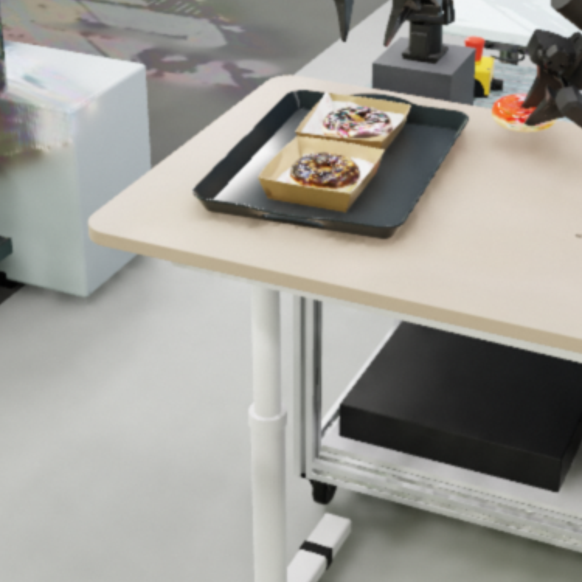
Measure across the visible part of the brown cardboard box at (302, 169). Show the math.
Real size ≈ 14.1 cm
Opposite edges: (267, 163), (369, 181)
Size in pixels = √((369 - 267)² + (181 - 163)²) = 104 px
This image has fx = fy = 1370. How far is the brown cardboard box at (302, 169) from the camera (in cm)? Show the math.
Depth = focal length · real size / size in pixels = 1370 · 14.1 / 104 = 185.7 cm
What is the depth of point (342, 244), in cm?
171.7
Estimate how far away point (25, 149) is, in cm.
312.0
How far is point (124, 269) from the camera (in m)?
3.425
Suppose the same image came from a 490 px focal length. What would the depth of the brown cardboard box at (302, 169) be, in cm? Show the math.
Depth = focal length · real size / size in pixels = 490 · 14.1 / 104 = 66.4 cm
